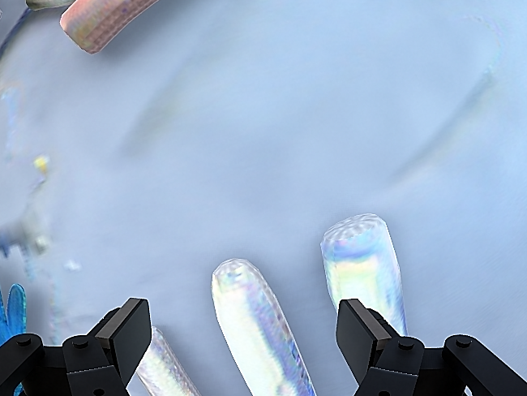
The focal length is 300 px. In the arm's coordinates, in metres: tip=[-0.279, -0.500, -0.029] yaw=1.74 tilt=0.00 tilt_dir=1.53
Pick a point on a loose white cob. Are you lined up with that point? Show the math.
Loose white cob: at (271, 383)
Where the gripper would land: (244, 270)
Error right in the image ≈ 0.018 m
Error up in the image ≈ -0.080 m
Image right, in the arm's axes = (cos(yaw), sin(yaw)) = (cos(1.74), sin(1.74)) = (-0.168, 0.986)
Image up, in the arm's axes = (-sin(yaw), cos(yaw)) = (-0.986, -0.168)
Move = error right · image right + error up · image up = 0.018 · (-0.168, 0.986) + (-0.080) · (-0.986, -0.168) = (0.076, 0.031) m
Target = tip + move = (-0.279, -0.500) + (0.076, 0.031) = (-0.203, -0.469) m
Distance to move = √(0.076² + 0.031²) = 0.082 m
Lined up (within 0.02 m)? 0.082 ≥ 0.02, so no
